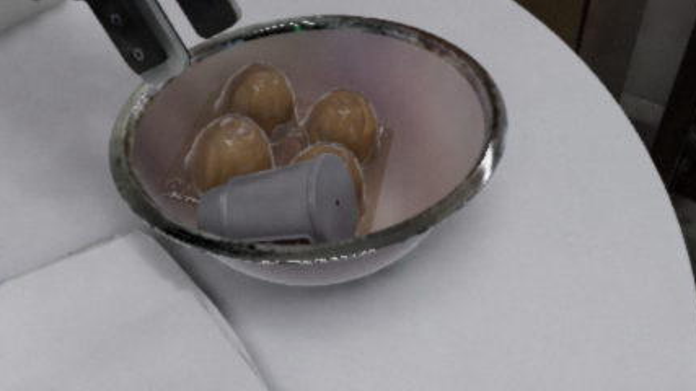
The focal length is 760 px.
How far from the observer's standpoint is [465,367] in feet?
1.174

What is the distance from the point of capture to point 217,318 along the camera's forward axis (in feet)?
1.219

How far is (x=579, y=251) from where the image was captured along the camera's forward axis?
407 millimetres

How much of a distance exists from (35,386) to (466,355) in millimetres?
199

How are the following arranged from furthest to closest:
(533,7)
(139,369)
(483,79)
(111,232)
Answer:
(533,7) → (111,232) → (483,79) → (139,369)

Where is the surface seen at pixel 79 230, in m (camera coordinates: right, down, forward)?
(-0.154, 0.020, 0.435)

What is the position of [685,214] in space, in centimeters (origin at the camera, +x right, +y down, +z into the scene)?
(65.0, 3.6, 144.4)

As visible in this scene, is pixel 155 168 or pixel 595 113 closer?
pixel 155 168

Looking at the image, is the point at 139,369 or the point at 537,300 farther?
the point at 537,300

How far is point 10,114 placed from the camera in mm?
517

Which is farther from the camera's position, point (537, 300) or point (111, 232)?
point (111, 232)

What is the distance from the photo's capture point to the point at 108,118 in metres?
0.510

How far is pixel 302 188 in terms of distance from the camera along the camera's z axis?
324mm

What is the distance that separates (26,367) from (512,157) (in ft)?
0.961

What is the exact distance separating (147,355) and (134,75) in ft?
0.847

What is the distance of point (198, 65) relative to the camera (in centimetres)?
43.4

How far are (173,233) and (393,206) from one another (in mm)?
147

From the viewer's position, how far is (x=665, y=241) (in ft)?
1.342

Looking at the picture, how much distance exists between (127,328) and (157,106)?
4.80 inches

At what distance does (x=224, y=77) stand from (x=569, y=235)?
0.218m

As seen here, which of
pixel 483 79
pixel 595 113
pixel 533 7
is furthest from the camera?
pixel 533 7

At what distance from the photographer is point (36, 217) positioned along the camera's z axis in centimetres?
44.4

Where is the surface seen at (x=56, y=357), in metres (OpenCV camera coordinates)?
(-0.135, 0.075, 0.350)
